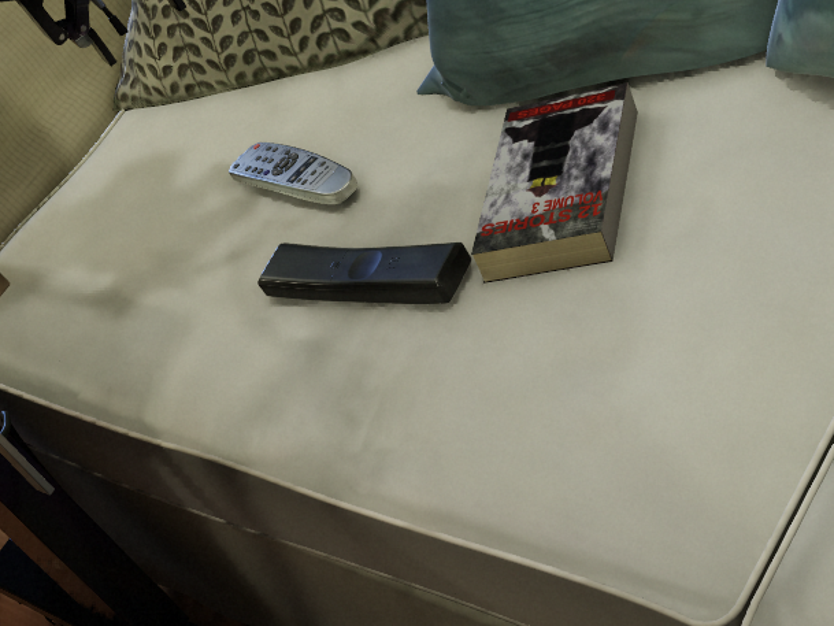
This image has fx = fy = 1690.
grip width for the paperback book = 0.11 metres
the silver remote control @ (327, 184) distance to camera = 1.46 metres
